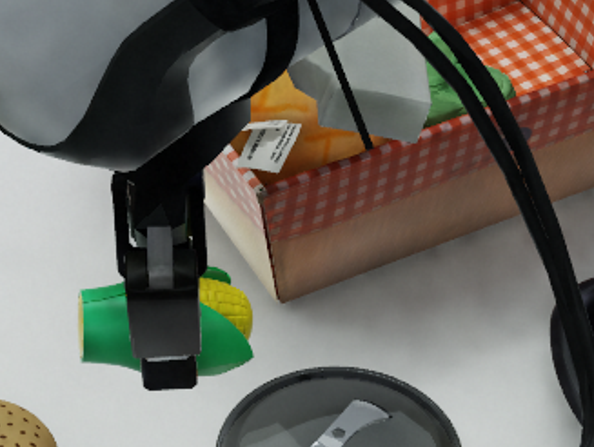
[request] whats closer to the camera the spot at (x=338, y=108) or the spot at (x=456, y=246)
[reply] The spot at (x=338, y=108)
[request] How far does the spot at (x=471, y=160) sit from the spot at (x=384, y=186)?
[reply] Approximately 0.05 meters
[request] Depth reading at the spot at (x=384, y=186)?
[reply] Approximately 1.36 meters
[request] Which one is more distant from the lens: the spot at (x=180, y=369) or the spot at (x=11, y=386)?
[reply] The spot at (x=11, y=386)
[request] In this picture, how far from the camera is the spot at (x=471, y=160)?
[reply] Approximately 1.38 meters
